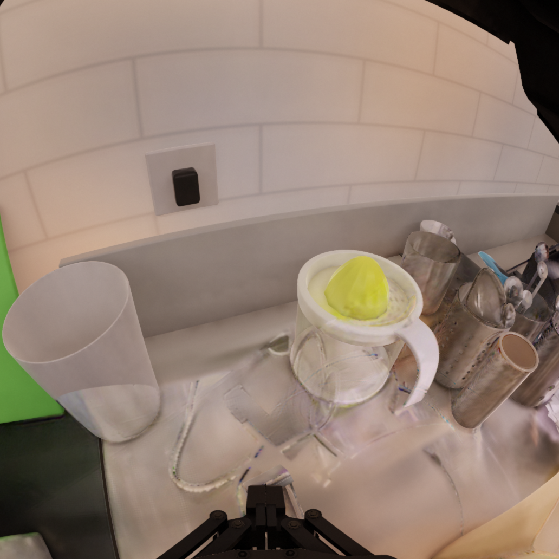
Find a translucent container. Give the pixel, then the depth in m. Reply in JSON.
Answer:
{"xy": [79, 312], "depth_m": 0.339}

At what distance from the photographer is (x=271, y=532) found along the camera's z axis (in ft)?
0.317

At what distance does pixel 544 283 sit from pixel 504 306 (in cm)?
22.0

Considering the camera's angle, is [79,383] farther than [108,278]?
No

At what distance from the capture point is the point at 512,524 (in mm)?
148

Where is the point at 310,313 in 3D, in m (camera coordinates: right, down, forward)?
(0.034, 0.037, 0.336)

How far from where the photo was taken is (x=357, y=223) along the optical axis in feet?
1.660

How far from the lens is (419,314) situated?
32.7cm

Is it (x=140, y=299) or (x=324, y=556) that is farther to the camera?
(x=140, y=299)

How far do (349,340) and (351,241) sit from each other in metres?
0.250

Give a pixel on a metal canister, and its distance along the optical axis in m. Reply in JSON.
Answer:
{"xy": [510, 359], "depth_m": 0.282}

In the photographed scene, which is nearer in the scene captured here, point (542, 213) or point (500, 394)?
point (500, 394)

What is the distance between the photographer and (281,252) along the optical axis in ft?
1.576

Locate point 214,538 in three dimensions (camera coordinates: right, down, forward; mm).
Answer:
(-27, 112, 101)

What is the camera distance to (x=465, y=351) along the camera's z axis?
1.216 feet

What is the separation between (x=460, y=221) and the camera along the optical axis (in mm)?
626

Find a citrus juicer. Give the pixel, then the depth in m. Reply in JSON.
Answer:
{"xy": [330, 292], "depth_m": 0.365}

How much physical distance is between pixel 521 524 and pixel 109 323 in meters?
0.487

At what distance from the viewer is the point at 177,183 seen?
335 millimetres

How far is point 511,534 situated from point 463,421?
0.240m
